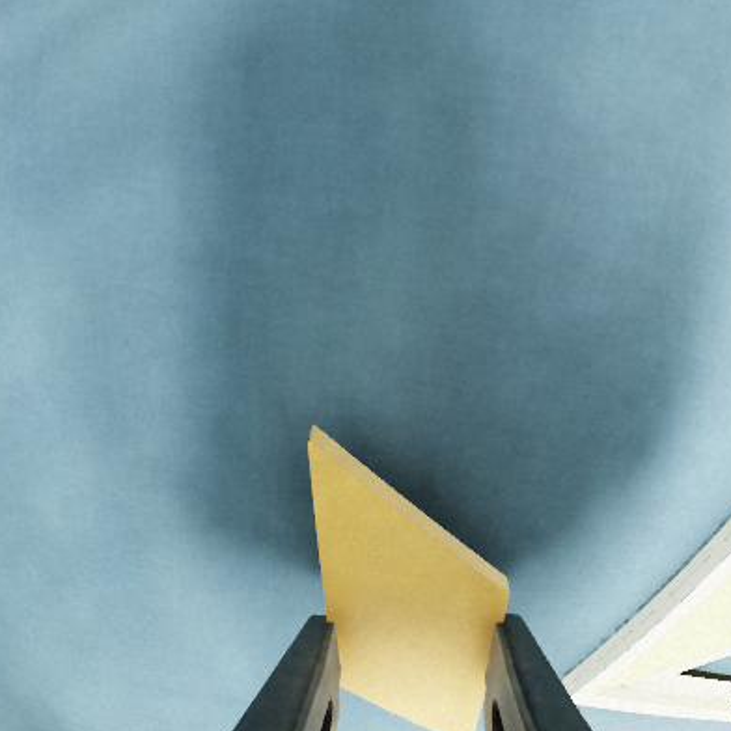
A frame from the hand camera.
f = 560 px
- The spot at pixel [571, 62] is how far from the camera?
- That's 62 mm.
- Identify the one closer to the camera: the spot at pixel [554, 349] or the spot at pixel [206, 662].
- Going with the spot at pixel [554, 349].
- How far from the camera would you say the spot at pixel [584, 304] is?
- Roughly 78 mm.
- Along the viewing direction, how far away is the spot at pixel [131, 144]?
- Somewhere near 72 mm.
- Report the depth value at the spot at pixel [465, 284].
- 78 mm.
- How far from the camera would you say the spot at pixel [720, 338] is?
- 78 mm or so.
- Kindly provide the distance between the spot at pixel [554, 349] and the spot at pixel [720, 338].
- Estimated: 29 mm.
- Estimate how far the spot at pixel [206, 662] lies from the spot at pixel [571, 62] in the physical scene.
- Roughly 151 mm in a straight line.
